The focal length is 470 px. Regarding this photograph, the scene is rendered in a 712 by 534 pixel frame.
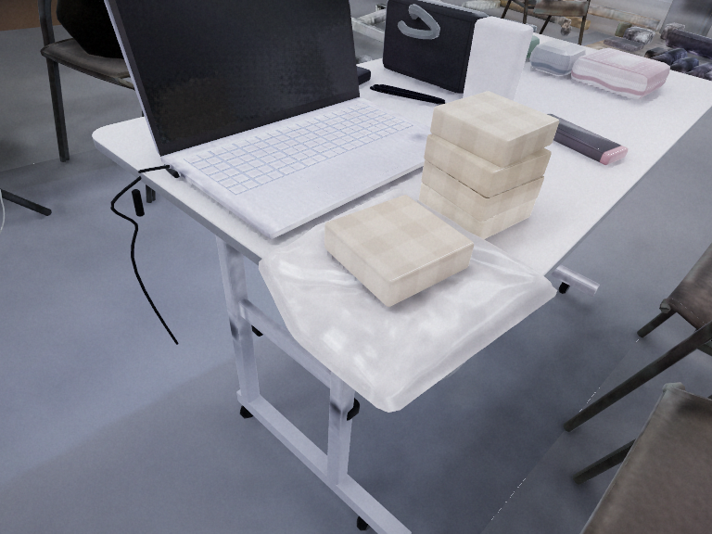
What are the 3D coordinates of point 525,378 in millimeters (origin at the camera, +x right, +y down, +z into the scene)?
(451, 296, 1233)

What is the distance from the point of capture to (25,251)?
4.973 ft

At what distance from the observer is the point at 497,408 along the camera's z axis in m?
1.159

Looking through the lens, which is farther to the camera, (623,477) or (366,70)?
(366,70)

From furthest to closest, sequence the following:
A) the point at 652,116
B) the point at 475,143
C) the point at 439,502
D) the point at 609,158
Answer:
the point at 439,502 → the point at 652,116 → the point at 609,158 → the point at 475,143

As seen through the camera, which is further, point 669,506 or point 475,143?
point 669,506

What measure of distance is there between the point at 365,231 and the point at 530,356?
1024 mm

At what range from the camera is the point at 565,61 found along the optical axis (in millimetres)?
994

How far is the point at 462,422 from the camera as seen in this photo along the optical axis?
1125mm

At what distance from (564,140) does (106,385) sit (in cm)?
112.2

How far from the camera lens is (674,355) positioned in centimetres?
84.0

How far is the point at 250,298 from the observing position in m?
1.410

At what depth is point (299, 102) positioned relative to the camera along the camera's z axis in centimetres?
72.7

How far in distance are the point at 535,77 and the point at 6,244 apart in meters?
1.597

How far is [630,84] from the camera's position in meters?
0.925

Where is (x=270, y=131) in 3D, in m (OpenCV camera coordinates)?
(-0.120, -0.192, 0.681)

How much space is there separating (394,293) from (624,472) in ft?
1.503

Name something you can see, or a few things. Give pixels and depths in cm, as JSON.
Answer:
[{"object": "tissue pack", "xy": [627, 72], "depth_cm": 92.8}, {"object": "checkered boxes", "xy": [472, 120], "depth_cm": 48.3}]
